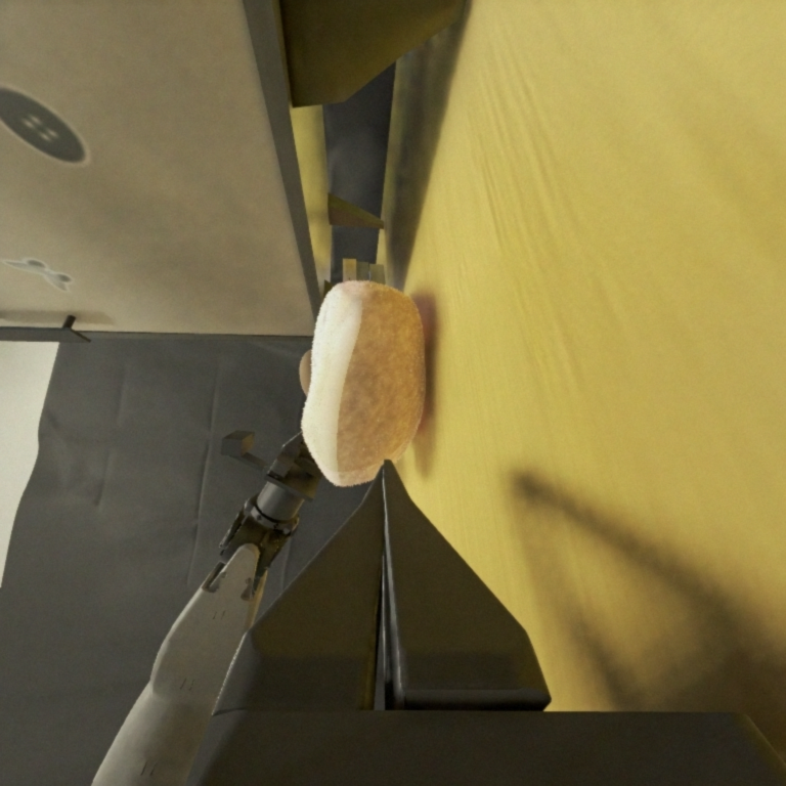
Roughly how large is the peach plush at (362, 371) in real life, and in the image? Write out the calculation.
True size ≈ 17.2 cm
Endpoints: (360, 280), (365, 481)
Size in the image = √((365 - 360)² + (481 - 280)²) = 201 px
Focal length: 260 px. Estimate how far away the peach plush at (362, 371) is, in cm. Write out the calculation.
Depth = focal length · true size / size in the image = 260 · 17.2 / 201 = 22.2 cm
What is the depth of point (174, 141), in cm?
19.9
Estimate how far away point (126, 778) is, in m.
0.28
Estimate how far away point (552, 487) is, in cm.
9.5
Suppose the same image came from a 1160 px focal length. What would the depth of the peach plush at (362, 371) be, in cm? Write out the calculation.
Depth = focal length · true size / size in the image = 1160 · 17.2 / 201 = 99.3 cm
